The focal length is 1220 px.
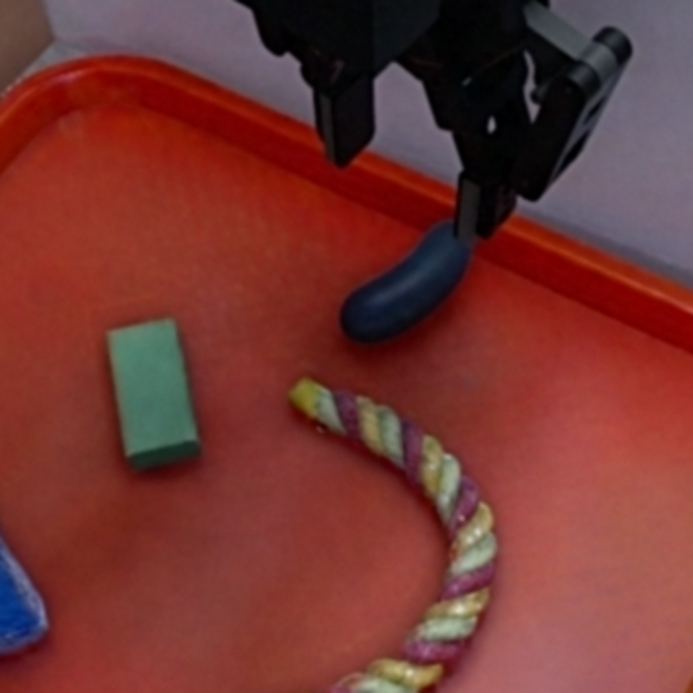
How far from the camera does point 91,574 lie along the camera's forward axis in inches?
18.25

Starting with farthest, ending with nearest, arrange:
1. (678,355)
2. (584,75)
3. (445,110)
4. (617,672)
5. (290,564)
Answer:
(678,355) → (290,564) → (617,672) → (445,110) → (584,75)

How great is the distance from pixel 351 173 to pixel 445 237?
0.213ft

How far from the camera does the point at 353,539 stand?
465 mm

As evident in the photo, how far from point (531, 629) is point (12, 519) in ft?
0.674

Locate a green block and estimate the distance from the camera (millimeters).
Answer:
(163, 394), 488 millimeters

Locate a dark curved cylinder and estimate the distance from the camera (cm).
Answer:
(410, 286), 49.7 cm

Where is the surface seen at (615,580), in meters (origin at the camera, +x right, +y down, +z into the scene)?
(0.101, 0.087, 0.450)

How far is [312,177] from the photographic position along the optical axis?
562mm

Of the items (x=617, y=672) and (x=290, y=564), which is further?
(x=290, y=564)

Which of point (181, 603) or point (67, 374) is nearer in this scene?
point (181, 603)

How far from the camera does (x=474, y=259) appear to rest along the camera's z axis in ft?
1.753

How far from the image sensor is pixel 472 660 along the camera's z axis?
0.437m

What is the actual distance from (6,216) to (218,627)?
22.6cm

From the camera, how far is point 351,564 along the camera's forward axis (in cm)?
46.0

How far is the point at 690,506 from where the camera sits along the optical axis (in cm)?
46.5

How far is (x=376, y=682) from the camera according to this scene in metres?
0.419

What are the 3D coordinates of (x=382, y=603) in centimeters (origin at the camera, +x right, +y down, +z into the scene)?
(1.4, 9.6, 45.1)

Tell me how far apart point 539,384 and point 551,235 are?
67 millimetres
